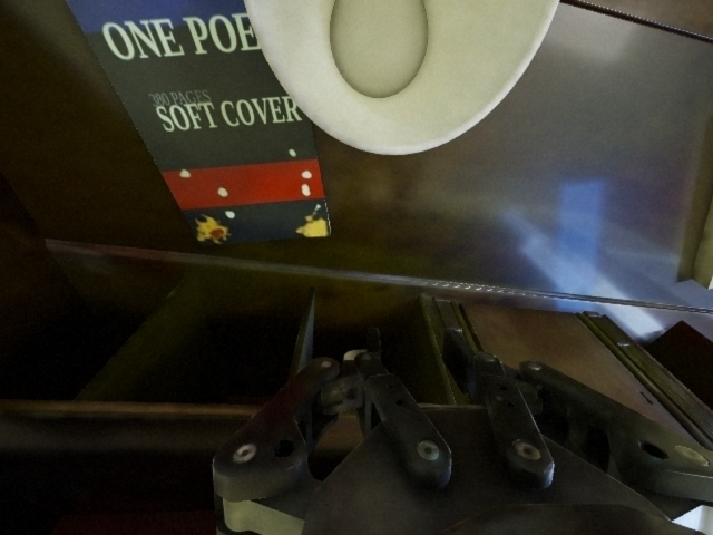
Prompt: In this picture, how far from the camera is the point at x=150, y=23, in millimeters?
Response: 134 millimeters

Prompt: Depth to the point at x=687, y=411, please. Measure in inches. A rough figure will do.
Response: 8 inches

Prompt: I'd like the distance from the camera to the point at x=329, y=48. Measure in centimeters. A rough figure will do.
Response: 15 centimeters

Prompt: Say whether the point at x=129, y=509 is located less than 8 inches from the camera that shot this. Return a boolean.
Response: false

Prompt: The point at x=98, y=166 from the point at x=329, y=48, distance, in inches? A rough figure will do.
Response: 8 inches

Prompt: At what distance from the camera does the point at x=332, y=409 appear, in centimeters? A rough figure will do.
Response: 11 centimeters

